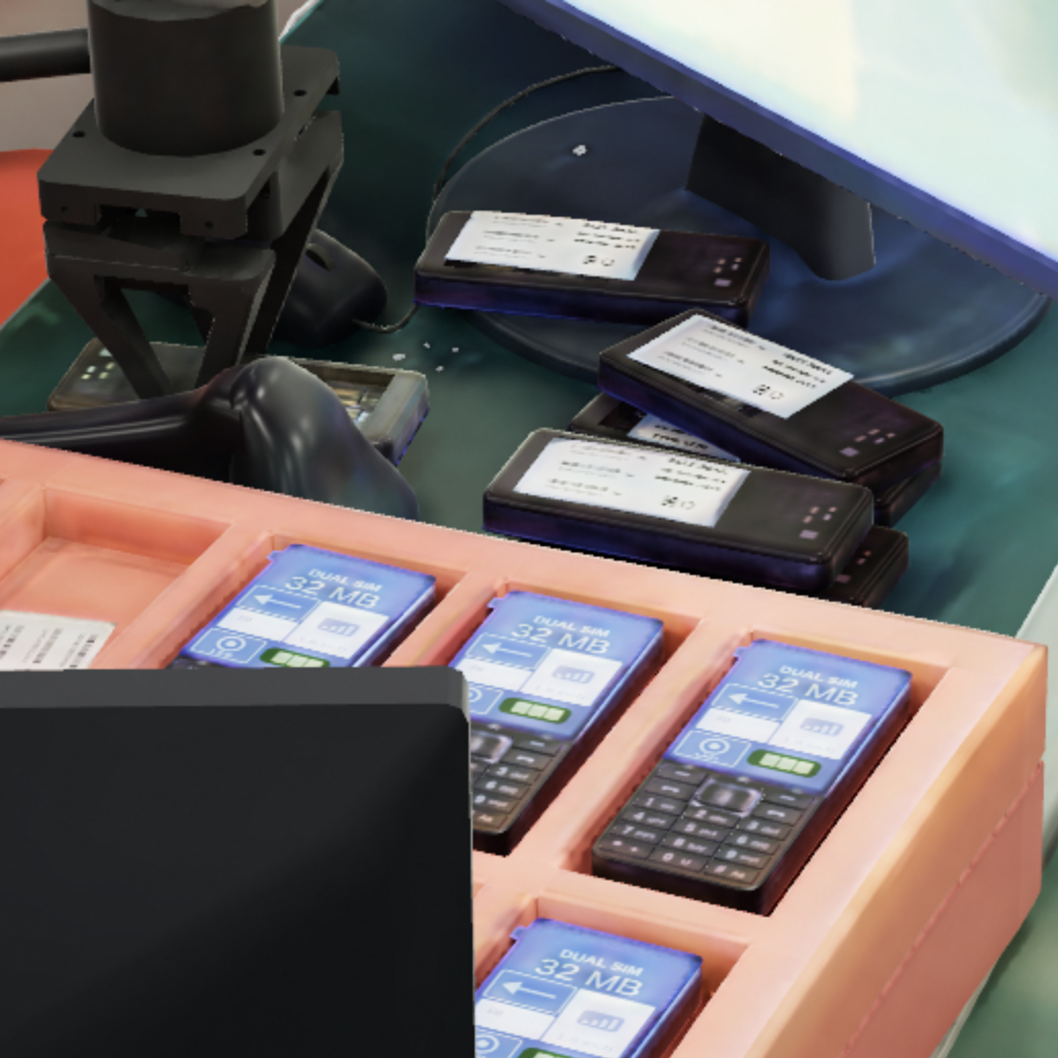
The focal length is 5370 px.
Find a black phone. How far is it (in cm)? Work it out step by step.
Pixel: (745, 504)
Edge pixels: (495, 476), (859, 542)
Size in the image = √((859 − 495)² + (542 − 476)²) = 370 px
Real size ≈ 11.4 cm
Depth = focal length × real size ÷ size in the image = 5370 × 11.4 ÷ 370 = 165.5 cm
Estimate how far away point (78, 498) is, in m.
1.518
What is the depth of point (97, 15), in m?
1.592
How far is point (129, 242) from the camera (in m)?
1.606
